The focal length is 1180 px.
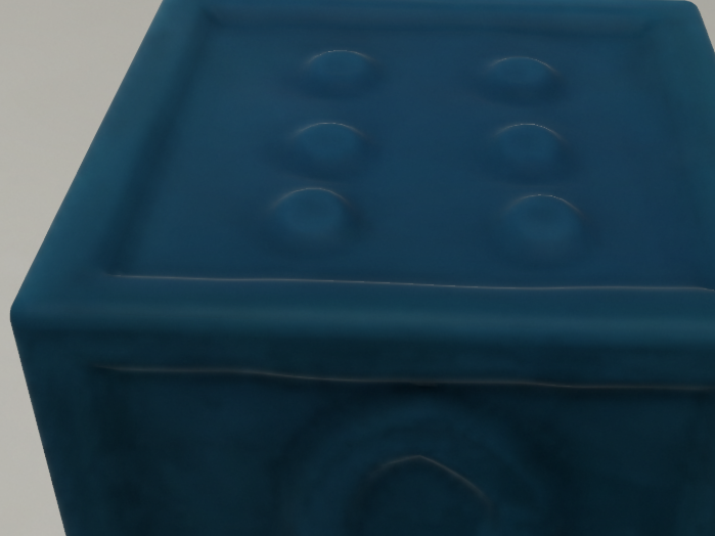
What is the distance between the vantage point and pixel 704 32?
0.112 metres

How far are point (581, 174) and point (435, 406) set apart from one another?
2.5cm

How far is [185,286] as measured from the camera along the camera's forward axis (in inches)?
3.18

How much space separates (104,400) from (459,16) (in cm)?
5.4

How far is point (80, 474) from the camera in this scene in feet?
0.288

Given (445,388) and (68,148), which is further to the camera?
(68,148)

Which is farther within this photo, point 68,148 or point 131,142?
point 68,148

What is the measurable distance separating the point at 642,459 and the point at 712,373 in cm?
1.1

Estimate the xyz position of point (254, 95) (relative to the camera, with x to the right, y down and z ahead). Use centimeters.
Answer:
(-0.9, -1.5, 10.6)

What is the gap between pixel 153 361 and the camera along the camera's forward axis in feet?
0.264

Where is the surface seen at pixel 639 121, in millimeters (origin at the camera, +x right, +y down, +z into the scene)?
(24, -13, 101)

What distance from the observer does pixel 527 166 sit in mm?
94

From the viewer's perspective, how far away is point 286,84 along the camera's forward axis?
0.354 feet

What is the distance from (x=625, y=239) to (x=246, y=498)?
3.5 cm

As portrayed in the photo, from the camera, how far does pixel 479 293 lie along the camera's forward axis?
7.9cm

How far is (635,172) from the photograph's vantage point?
95 millimetres
